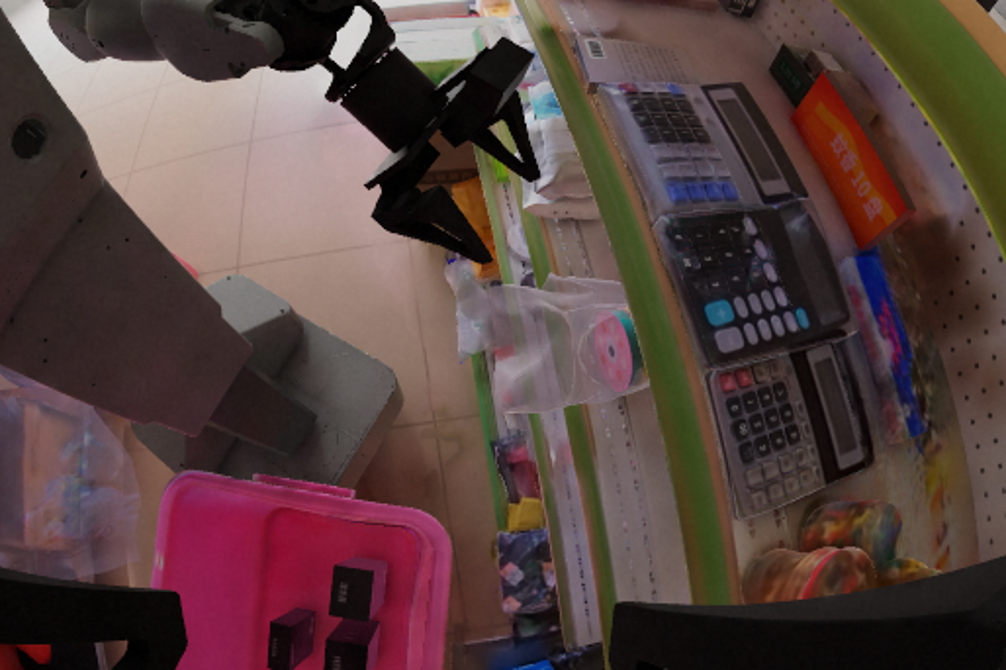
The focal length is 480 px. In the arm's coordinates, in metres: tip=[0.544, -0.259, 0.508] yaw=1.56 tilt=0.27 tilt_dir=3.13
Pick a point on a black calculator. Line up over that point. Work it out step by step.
Black calculator: pixel (723, 269)
Where the gripper would land: (442, 531)
Error right in the picture ≈ 0.219 m
Error up in the picture ≈ 0.189 m
Picture right, in the arm's axes = (cos(yaw), sin(yaw)) = (cos(1.56), sin(1.56)) = (0.011, 1.000)
Picture up, in the arm's axes = (-sin(yaw), cos(yaw)) = (-1.000, 0.011)
Move = error right × picture right + error up × picture up = 0.219 × (0.011, 1.000) + 0.189 × (-1.000, 0.011) = (-0.187, 0.221) m
Goal = tip + move = (0.544, -0.259) + (-0.187, 0.221) = (0.357, -0.038) m
Length of the move = √((-0.187)² + 0.221²) = 0.289 m
Lined up already (within 0.02 m)? 0.289 ≥ 0.02, so no
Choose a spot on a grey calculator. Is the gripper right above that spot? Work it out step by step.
Grey calculator: pixel (674, 142)
Where the gripper would land: (442, 531)
Error right in the picture ≈ 0.206 m
Error up in the picture ≈ 0.313 m
Picture right, in the arm's axes = (cos(yaw), sin(yaw)) = (cos(1.56), sin(1.56)) = (0.011, 1.000)
Picture up, in the arm's axes = (-sin(yaw), cos(yaw)) = (-1.000, 0.011)
Move = error right × picture right + error up × picture up = 0.206 × (0.011, 1.000) + 0.313 × (-1.000, 0.011) = (-0.311, 0.209) m
Goal = tip + move = (0.544, -0.259) + (-0.311, 0.209) = (0.233, -0.050) m
Length of the move = √((-0.311)² + 0.209²) = 0.375 m
Lined up (within 0.02 m)? 0.375 ≥ 0.02, so no
